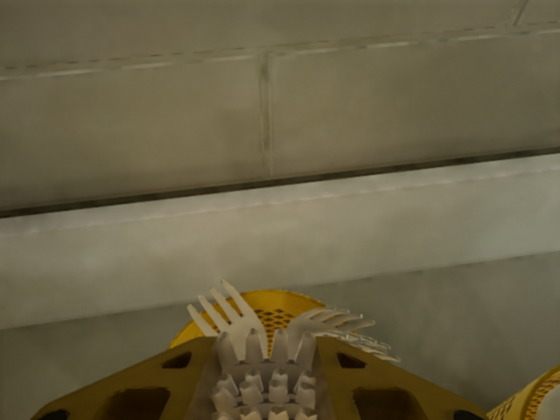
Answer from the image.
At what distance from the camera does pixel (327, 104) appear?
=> 18.8 centimeters
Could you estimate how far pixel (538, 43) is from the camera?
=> 17.9 centimeters
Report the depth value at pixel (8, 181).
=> 19.5 centimeters
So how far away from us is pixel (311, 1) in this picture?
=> 14.8 centimeters
